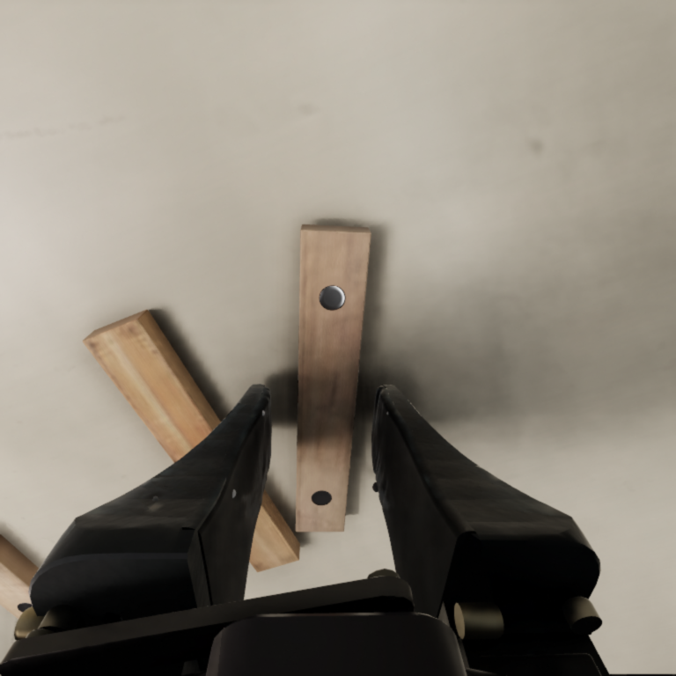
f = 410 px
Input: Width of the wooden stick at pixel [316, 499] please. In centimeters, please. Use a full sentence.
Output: Measured across, the wooden stick at pixel [316, 499] comes to 1.8 centimeters.
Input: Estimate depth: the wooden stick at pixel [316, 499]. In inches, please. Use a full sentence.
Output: Seen from the camera, the wooden stick at pixel [316, 499] lies at a depth of 5.6 inches.
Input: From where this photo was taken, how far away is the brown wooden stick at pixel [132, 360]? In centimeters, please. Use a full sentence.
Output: The brown wooden stick at pixel [132, 360] is at a depth of 11.6 centimeters.
